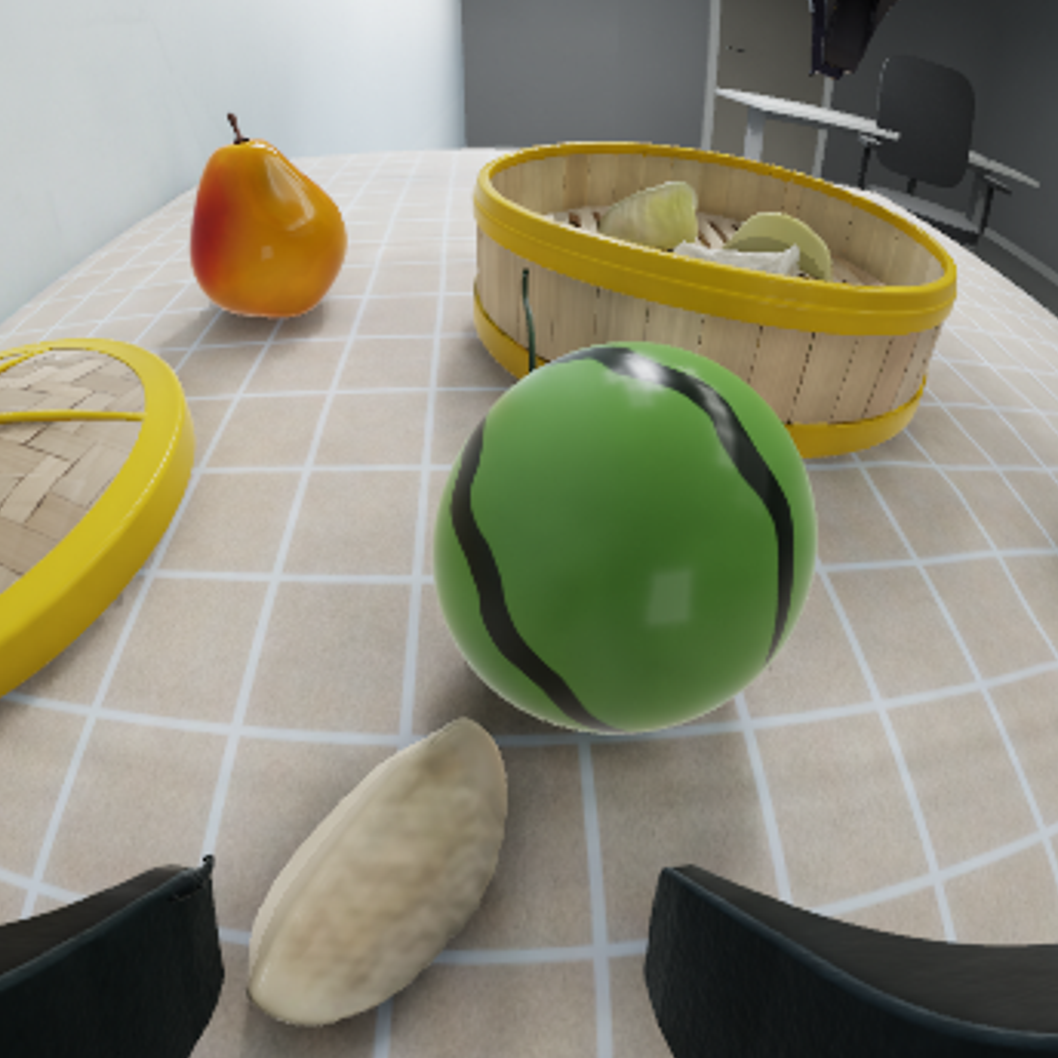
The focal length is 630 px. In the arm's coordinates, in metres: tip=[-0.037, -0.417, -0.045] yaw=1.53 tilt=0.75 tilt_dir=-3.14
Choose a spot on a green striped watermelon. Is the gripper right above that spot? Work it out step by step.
Green striped watermelon: pixel (601, 610)
Going straight down, the gripper lands at: (438, 959)
Error right in the picture ≈ 0.026 m
Error up in the picture ≈ 0.041 m
Picture right, in the arm's axes = (cos(yaw), sin(yaw)) = (cos(1.53), sin(1.53)) = (0.041, 0.999)
Picture up, in the arm's axes = (-sin(yaw), cos(yaw)) = (-0.999, 0.041)
Move = error right × picture right + error up × picture up = 0.026 × (0.041, 0.999) + 0.041 × (-0.999, 0.041) = (-0.040, 0.028) m
New position = tip + move = (-0.037, -0.417) + (-0.040, 0.028) = (-0.077, -0.389) m
Distance to move = √((-0.040)² + 0.028²) = 0.049 m
Lined up (within 0.02 m)? 0.049 ≥ 0.02, so no
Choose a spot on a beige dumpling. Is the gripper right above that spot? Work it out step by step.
Beige dumpling: pixel (339, 896)
Going straight down, the gripper lands at: (438, 959)
Error right in the picture ≈ -0.014 m
Error up in the picture ≈ 0.007 m
Picture right, in the arm's axes = (cos(yaw), sin(yaw)) = (cos(1.53), sin(1.53)) = (0.041, 0.999)
Picture up, in the arm's axes = (-sin(yaw), cos(yaw)) = (-0.999, 0.041)
Move = error right × picture right + error up × picture up = -0.014 × (0.041, 0.999) + 0.007 × (-0.999, 0.041) = (-0.008, -0.014) m
New position = tip + move = (-0.037, -0.417) + (-0.008, -0.014) = (-0.045, -0.431) m
Distance to move = √((-0.008)² + (-0.014)²) = 0.016 m
Lined up (within 0.02 m)? 0.016 < 0.02, so yes
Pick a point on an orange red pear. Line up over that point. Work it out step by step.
Orange red pear: pixel (250, 189)
Going straight down, the gripper lands at: (438, 959)
Error right in the picture ≈ -0.080 m
Error up in the picture ≈ 0.265 m
Picture right, in the arm's axes = (cos(yaw), sin(yaw)) = (cos(1.53), sin(1.53)) = (0.041, 0.999)
Picture up, in the arm's axes = (-sin(yaw), cos(yaw)) = (-0.999, 0.041)
Move = error right × picture right + error up × picture up = -0.080 × (0.041, 0.999) + 0.265 × (-0.999, 0.041) = (-0.268, -0.069) m
New position = tip + move = (-0.037, -0.417) + (-0.268, -0.069) = (-0.305, -0.486) m
Distance to move = √((-0.268)² + (-0.069)²) = 0.277 m
Lined up before the move (within 0.02 m)? 0.277 ≥ 0.02, so no
